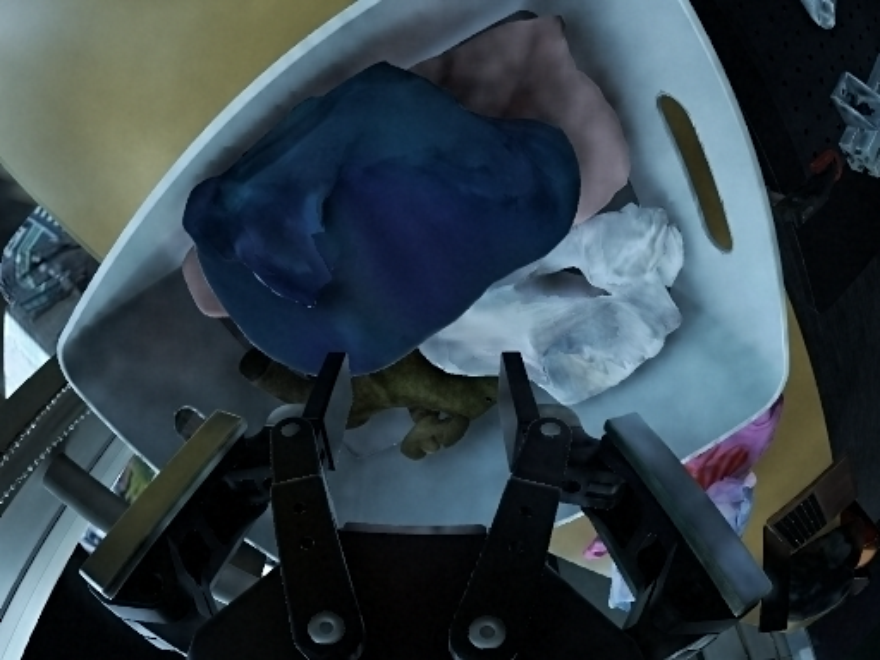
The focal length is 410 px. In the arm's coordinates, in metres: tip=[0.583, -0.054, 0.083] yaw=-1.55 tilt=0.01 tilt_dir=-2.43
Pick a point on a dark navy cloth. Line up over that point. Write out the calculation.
Dark navy cloth: at (365, 239)
Spot straight below the gripper: (428, 301)
Gap right in the picture ≈ -0.027 m
Gap up in the picture ≈ 0.034 m
Picture right, in the arm's axes = (cos(yaw), sin(yaw)) = (cos(-1.55), sin(-1.55)) = (0.021, -1.000)
Picture up, in the arm's axes = (-sin(yaw), cos(yaw)) = (1.000, 0.021)
Move = gap right · picture right + gap up · picture up = -0.027 · (0.021, -1.000) + 0.034 · (1.000, 0.021) = (0.033, 0.028) m
Target = tip + move = (0.583, -0.054) + (0.033, 0.028) = (0.616, -0.026) m
Length of the move = √(0.033² + 0.028²) = 0.043 m
Lined up already (within 0.02 m)? 0.043 ≥ 0.02, so no
